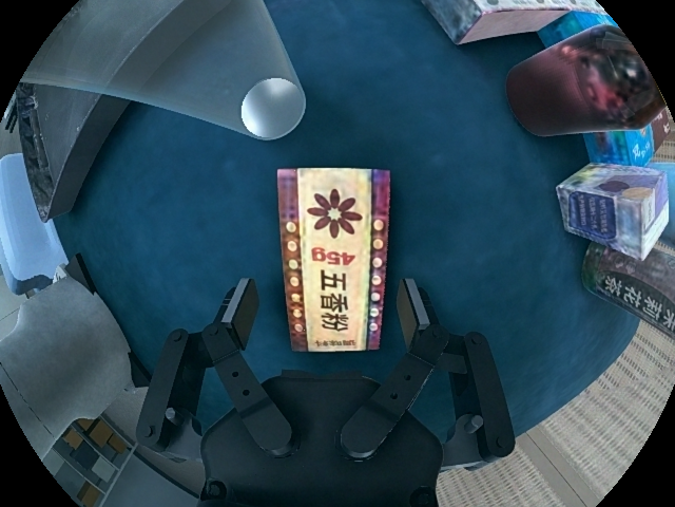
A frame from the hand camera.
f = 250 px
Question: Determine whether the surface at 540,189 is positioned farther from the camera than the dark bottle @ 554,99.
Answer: Yes.

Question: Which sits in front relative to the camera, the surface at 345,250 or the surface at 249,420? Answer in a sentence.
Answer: The surface at 249,420 is nearer the lens.

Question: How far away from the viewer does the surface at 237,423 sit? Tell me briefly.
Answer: Estimated at 0.07 m.

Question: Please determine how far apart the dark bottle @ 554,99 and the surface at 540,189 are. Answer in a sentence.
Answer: The distance is about 0.08 m.

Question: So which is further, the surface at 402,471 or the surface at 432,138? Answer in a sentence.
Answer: The surface at 432,138 is deeper.

